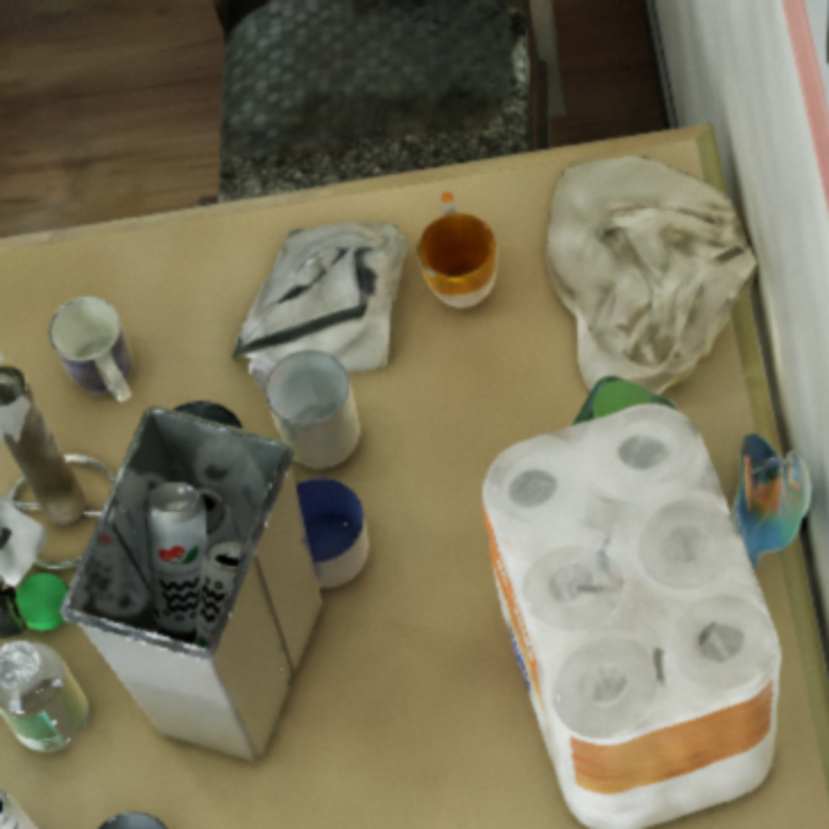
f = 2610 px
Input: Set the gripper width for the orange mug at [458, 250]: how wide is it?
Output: 0.3 ft
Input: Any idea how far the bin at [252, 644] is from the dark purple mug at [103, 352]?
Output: 1.5 ft
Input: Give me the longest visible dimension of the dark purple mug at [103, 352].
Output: 0.4 ft
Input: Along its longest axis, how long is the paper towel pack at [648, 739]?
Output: 1.3 ft
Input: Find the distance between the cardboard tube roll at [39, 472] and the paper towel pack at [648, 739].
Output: 2.4 ft
